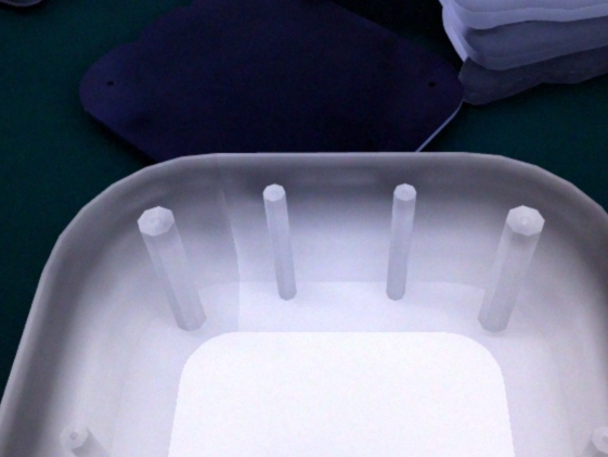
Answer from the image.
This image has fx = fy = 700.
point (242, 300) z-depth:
14 cm.
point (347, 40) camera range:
22 cm.
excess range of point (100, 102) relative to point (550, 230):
9 cm.
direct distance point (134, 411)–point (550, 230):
8 cm.
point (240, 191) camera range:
13 cm.
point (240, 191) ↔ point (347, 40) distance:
11 cm.
